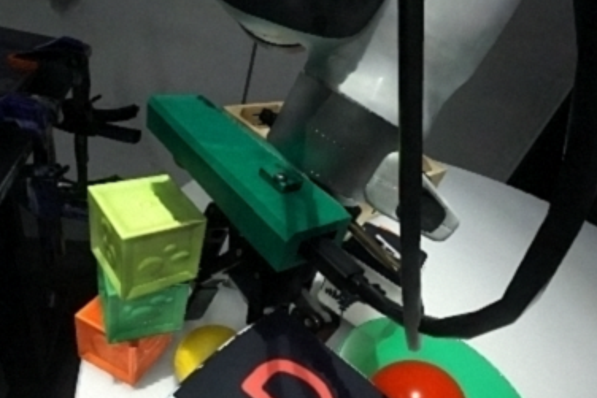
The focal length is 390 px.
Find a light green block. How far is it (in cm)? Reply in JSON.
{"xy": [142, 213], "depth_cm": 23.5}
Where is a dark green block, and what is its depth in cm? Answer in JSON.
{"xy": [143, 309], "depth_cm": 27.4}
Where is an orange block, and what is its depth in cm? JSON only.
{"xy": [123, 367], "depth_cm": 31.1}
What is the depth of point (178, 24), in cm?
116.1
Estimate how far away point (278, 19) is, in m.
0.197
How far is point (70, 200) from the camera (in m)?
0.506
